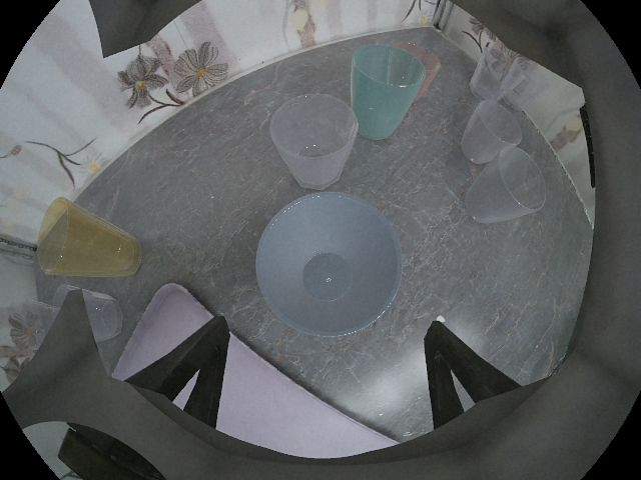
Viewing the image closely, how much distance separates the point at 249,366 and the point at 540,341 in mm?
418

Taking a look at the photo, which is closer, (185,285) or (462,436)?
(462,436)

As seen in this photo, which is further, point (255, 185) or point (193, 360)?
point (255, 185)

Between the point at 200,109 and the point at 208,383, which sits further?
the point at 200,109

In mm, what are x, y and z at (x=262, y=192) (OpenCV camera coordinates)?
(-72, -59, 295)

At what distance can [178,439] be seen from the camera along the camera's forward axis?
0.010 metres

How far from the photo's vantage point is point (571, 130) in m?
0.290

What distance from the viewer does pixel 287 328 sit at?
0.260 metres

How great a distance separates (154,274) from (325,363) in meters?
0.248

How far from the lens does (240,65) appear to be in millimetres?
359

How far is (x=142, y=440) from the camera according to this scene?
0.008 meters

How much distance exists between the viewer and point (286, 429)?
0.750 ft

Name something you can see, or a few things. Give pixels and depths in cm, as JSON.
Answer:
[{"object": "frosted clear glass", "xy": [486, 201], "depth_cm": 23.0}, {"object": "blue glass", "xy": [342, 241], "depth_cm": 22.4}, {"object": "yellow glass", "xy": [98, 244], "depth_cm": 18.8}, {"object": "teal glass", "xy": [374, 96], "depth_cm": 21.8}]

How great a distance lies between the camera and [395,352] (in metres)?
0.252

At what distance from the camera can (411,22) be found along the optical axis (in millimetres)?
406

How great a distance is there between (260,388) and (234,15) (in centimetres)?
54.4

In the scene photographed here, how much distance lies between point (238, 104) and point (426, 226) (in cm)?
32.9

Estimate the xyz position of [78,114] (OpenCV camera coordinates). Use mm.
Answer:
(-407, -212, 224)
